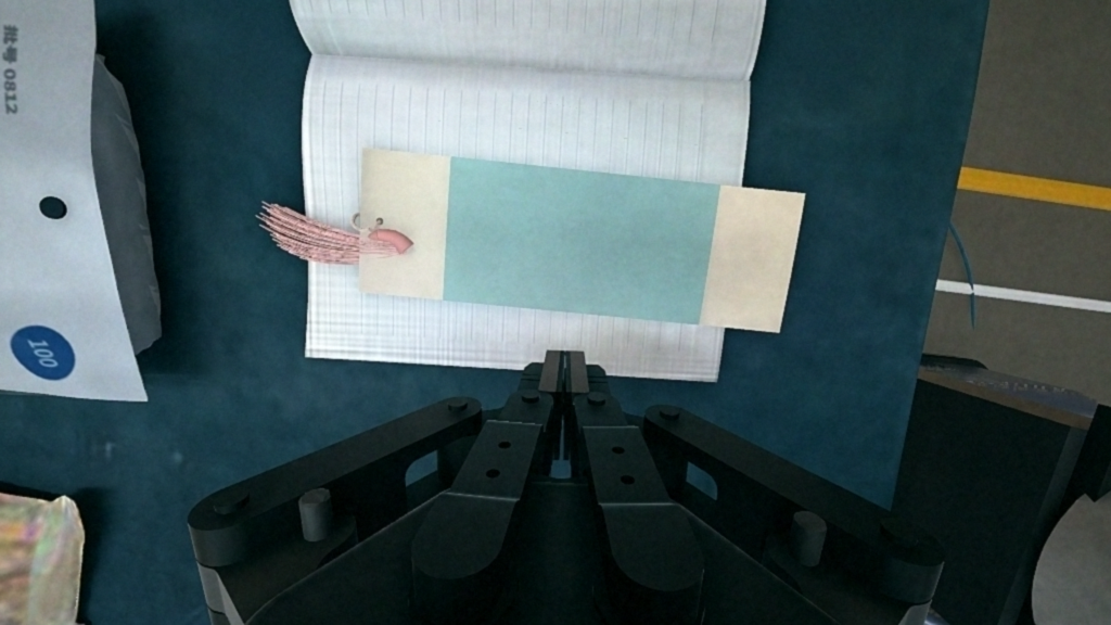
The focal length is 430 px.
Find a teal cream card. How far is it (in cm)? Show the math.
Position in the image: (688, 269)
Opposite edges: (266, 210), (792, 263)
Span in the image = sqrt((792 - 266)^2 + (263 - 210)^2) = 529 px
Real span ≈ 25.7 cm
Distance = focal length * real span / span in the image = 430 * 25.7 / 529 = 20.9 cm
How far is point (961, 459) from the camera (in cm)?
28.5
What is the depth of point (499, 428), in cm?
9.1
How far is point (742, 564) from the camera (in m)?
0.066
